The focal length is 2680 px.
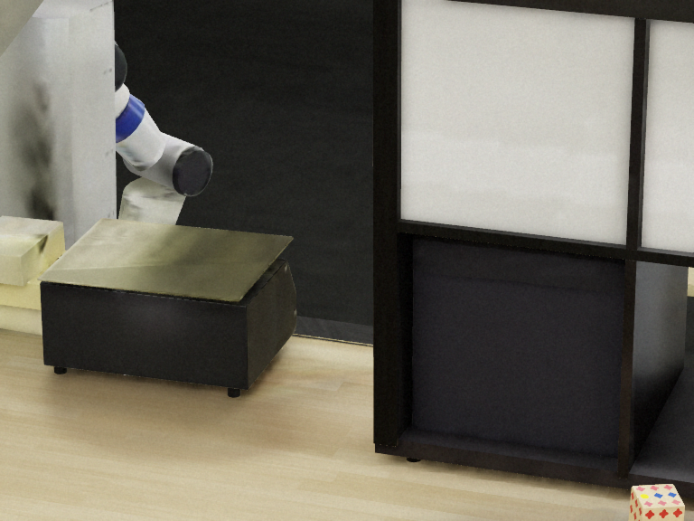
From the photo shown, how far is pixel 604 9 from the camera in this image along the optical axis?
363.8cm

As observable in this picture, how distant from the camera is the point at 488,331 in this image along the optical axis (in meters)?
3.932

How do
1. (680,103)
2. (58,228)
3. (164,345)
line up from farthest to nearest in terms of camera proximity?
(58,228) → (164,345) → (680,103)

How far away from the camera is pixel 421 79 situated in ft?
12.394

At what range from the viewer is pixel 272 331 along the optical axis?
4.308 m

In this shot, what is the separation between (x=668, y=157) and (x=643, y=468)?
48.8 cm

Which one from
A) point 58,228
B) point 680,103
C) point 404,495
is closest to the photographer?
point 680,103

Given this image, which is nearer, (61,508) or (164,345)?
(61,508)

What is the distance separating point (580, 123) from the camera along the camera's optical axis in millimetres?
3727

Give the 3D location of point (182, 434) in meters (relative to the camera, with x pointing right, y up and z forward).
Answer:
(-0.252, -0.267, 4.121)

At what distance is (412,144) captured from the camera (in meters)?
3.819

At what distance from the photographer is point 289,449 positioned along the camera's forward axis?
4.073 metres

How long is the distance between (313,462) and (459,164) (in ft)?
1.759

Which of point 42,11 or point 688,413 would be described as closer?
point 688,413

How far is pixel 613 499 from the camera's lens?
12.845 ft

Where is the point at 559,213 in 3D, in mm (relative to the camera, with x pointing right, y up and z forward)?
(300, 67, 3787)

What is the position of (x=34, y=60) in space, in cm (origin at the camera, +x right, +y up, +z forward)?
(-53.4, 34.3, 459.5)

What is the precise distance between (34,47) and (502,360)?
112.2 cm

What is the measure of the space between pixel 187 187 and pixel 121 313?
0.939 metres

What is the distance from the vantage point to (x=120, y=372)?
14.033ft

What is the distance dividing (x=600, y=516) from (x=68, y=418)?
0.865 meters

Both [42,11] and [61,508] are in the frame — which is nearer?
[61,508]

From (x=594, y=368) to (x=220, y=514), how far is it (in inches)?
22.90
